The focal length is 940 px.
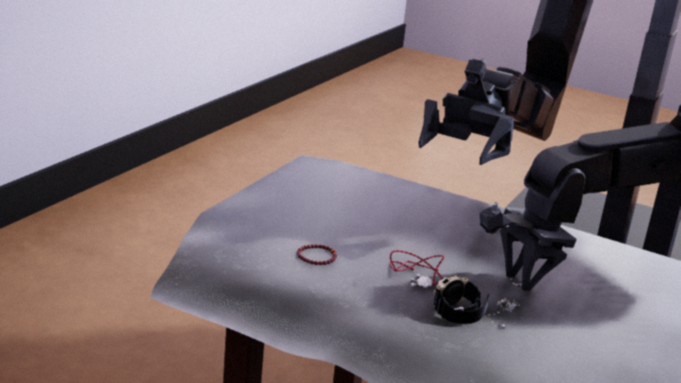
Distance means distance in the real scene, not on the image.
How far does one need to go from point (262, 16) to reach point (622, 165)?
2038mm

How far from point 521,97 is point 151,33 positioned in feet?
4.544

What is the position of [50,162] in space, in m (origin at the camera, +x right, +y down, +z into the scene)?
(-0.762, -0.076, 2.472)

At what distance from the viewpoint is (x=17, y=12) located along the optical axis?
2.224m

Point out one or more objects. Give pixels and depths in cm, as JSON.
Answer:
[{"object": "red cord necklace", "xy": [427, 282], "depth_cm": 138.1}, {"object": "red bead bracelet", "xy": [314, 246], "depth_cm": 145.8}]

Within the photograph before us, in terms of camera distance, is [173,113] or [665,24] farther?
[173,113]

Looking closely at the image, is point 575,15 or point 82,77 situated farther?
point 82,77

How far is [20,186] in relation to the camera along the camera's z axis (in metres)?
2.379

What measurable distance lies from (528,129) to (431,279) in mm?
506

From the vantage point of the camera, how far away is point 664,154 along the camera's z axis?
1357 millimetres

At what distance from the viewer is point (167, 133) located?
2.873 meters

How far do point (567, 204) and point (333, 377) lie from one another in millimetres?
691

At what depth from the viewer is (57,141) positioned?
2471 millimetres

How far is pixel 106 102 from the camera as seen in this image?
2603 millimetres

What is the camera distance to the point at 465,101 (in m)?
1.507

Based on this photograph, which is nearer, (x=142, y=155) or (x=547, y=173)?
(x=547, y=173)

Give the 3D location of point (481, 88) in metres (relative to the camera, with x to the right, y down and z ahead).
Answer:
(0.223, -0.163, 1.481)

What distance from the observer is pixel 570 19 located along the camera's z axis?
68.06 inches
